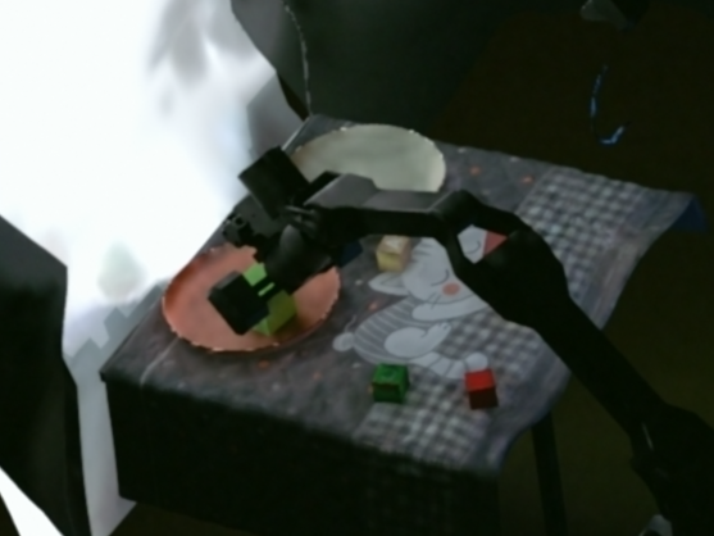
Would you say the small wooden block at 392,248 sits under 2 metres away from the camera?
A. No
B. Yes
A
Please verify whether the lens is less than 2.7 metres from the small green cube at 385,380.
A. No
B. Yes
A
Distance of the small red block at 477,384 from the lens?
A. 4.26 metres
B. 2.16 metres
C. 8.41 metres
A
Now find how far the small red block at 477,384 is from point 476,414.
A. 0.02 metres
B. 0.03 metres
B
Tell me how far into the scene point 444,498 sits, measured from the camera.
A. 2.24 metres
B. 4.24 metres
B
Point 218,289 is less than 8.3 metres from camera, true?
A. Yes
B. No
A
